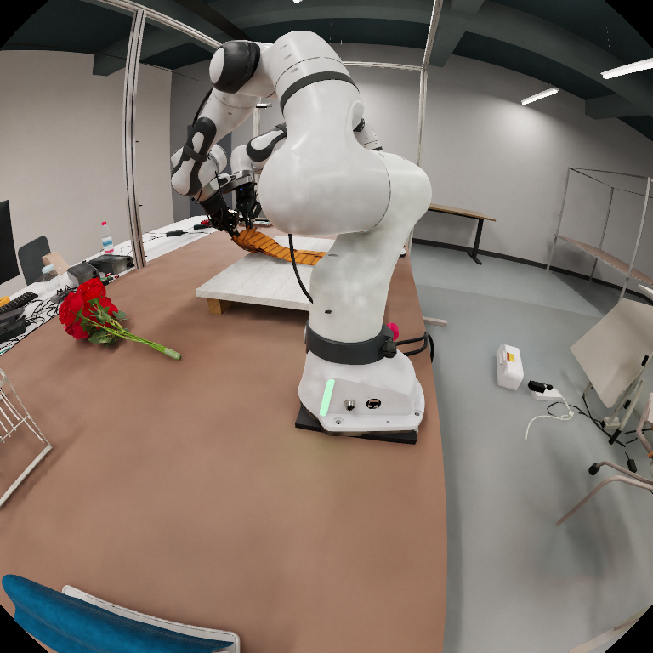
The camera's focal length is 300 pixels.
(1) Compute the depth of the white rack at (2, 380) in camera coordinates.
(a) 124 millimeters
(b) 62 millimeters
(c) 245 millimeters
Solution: (c) 245 millimeters
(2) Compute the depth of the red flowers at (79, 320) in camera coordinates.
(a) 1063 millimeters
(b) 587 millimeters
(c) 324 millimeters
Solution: (b) 587 millimeters
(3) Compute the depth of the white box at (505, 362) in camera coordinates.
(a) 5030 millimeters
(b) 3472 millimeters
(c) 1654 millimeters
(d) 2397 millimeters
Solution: (c) 1654 millimeters
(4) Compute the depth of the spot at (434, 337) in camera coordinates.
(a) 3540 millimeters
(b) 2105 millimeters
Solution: (b) 2105 millimeters
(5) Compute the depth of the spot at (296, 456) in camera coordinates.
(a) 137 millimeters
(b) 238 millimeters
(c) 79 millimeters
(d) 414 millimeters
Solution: (d) 414 millimeters
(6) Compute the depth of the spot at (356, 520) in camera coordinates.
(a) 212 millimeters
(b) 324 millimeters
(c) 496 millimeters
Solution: (b) 324 millimeters
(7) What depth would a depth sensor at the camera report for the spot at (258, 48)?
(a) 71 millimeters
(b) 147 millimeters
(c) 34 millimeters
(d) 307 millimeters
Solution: (d) 307 millimeters
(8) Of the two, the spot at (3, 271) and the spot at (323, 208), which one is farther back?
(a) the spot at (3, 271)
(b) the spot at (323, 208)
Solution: (a) the spot at (3, 271)
